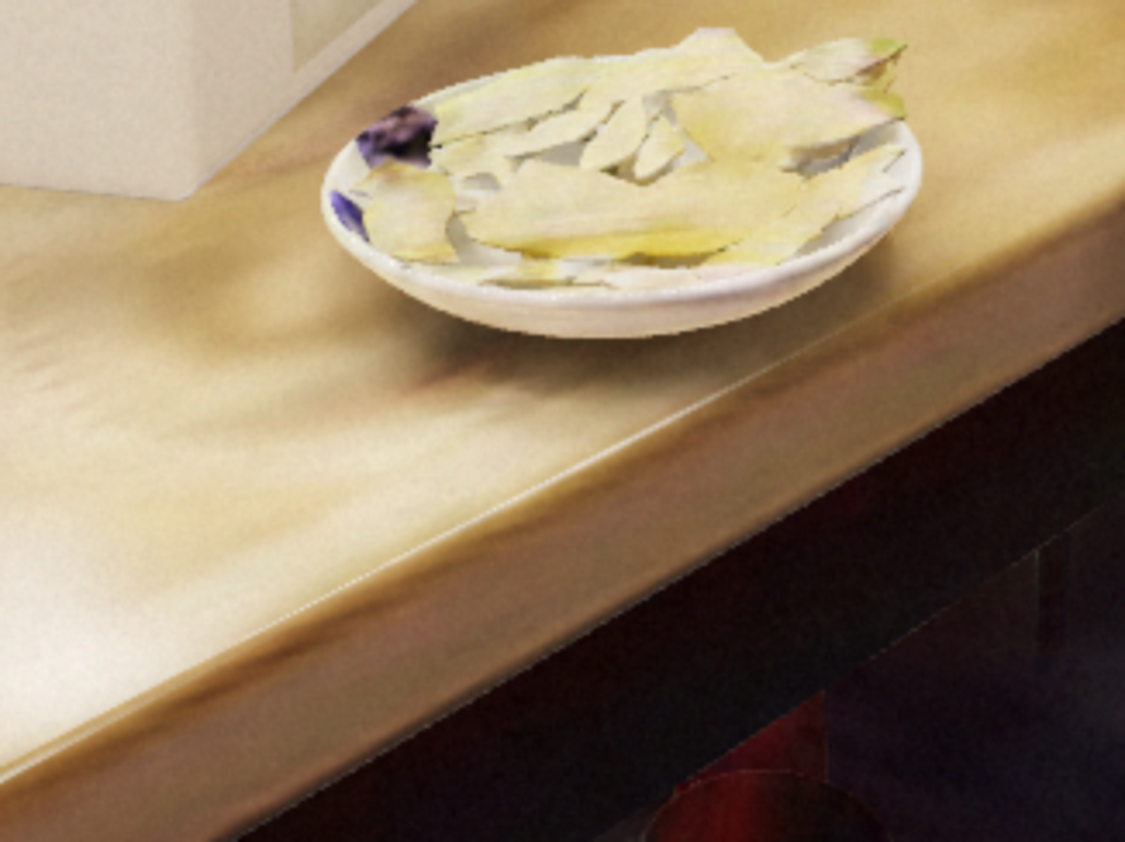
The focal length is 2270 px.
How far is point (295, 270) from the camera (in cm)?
55.0
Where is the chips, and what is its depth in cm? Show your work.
Pixel: (678, 219)
Edge pixels: (477, 210), (793, 210)
Span in pixels = 793 - 477 = 316 px
True span: about 7.0 cm
Depth = focal length * true span / span in pixels = 2270 * 7.0 / 316 = 50.3 cm
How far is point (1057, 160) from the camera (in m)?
0.57
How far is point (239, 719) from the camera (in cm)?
41.0
